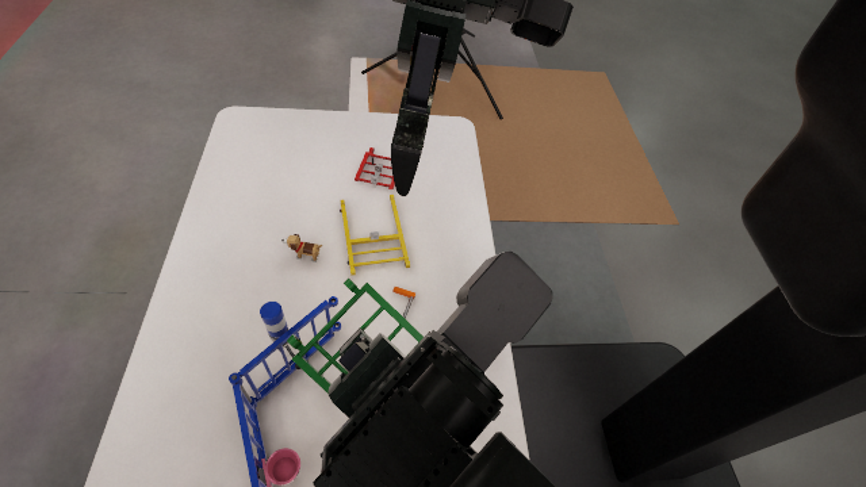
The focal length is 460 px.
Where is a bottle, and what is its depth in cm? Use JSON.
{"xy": [276, 315], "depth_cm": 60.8}
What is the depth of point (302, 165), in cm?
98.7
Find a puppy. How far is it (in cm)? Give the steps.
Location: (291, 242)
Opposite edges: (282, 239), (319, 256)
Apparent span = sqrt((319 - 282)**2 + (256 - 239)**2) = 41 px
Real span ~ 7.1 cm
Depth = focal length * real span / apparent span = 460 * 7.1 / 41 = 79.7 cm
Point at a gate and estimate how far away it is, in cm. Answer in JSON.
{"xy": [372, 237], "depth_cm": 87.0}
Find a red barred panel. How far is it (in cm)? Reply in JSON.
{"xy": [374, 177], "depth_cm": 95.5}
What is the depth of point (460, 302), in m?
0.31
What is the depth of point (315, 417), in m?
0.68
